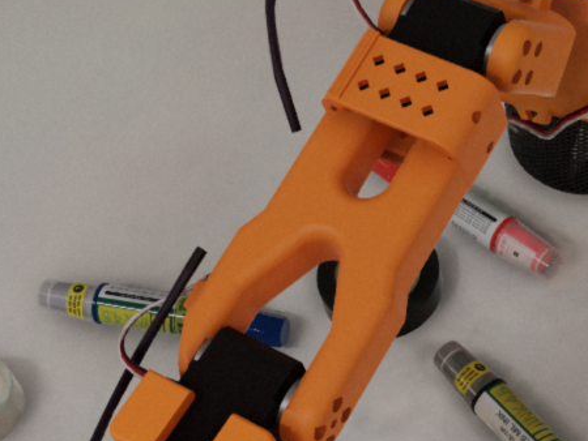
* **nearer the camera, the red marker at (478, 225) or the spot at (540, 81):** the spot at (540, 81)
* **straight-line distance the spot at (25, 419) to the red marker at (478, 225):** 9.6 inches
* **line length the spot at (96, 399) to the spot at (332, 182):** 12.4 inches
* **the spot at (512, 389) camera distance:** 29.3 inches
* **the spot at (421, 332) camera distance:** 30.4 inches
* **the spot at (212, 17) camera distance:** 36.4 inches
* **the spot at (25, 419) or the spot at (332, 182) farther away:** the spot at (25, 419)
